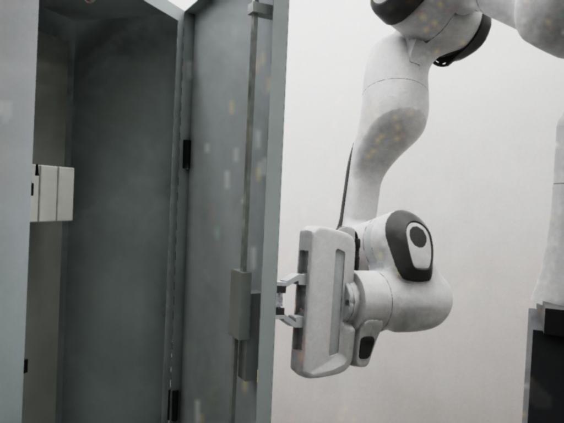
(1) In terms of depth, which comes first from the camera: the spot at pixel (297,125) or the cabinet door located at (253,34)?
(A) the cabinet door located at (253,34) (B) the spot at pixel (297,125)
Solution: A
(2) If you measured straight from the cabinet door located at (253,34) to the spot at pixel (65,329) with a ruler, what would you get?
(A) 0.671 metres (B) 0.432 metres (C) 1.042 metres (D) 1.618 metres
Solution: A
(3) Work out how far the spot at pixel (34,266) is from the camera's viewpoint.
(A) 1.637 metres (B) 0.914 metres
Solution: B
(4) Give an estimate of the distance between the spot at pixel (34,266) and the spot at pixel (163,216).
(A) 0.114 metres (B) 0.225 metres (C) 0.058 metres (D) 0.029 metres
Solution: B
